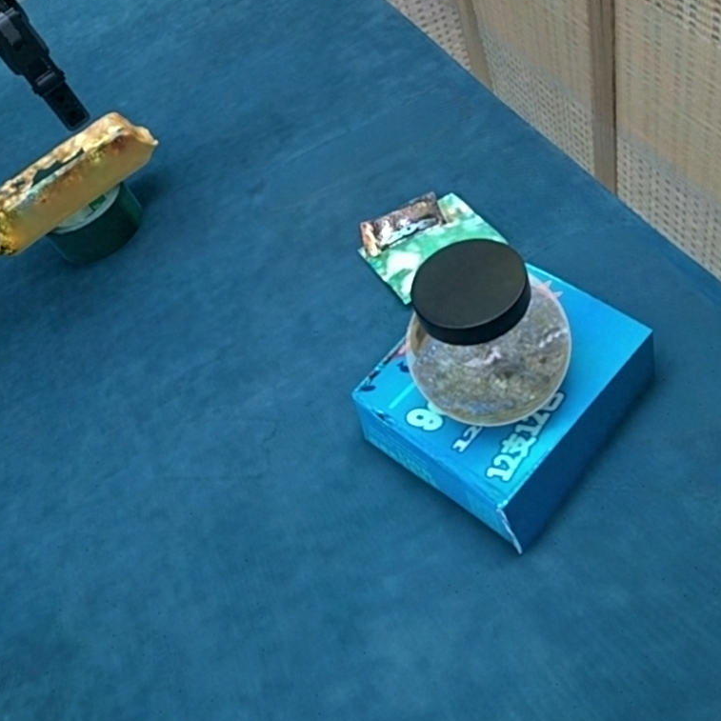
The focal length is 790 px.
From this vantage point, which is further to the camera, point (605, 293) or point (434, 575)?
point (605, 293)

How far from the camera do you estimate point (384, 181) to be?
2.445 ft

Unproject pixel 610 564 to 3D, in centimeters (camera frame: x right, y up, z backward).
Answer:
(15.0, -12.2, -47.8)

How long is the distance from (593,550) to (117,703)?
32.7 centimetres

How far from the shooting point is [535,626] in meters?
0.470

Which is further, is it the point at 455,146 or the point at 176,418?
the point at 455,146

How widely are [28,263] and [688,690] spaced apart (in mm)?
743

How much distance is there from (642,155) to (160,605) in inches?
38.74

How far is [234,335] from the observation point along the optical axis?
68.8 cm

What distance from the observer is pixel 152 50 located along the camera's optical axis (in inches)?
41.37

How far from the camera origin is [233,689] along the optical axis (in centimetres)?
50.4

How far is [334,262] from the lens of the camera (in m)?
0.703

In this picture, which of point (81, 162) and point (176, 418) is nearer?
point (176, 418)

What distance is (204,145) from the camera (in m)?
0.878

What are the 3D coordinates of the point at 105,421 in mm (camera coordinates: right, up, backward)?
(-221, -53, -677)

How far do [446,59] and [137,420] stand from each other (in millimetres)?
490

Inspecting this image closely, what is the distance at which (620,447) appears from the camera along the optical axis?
20.42 inches
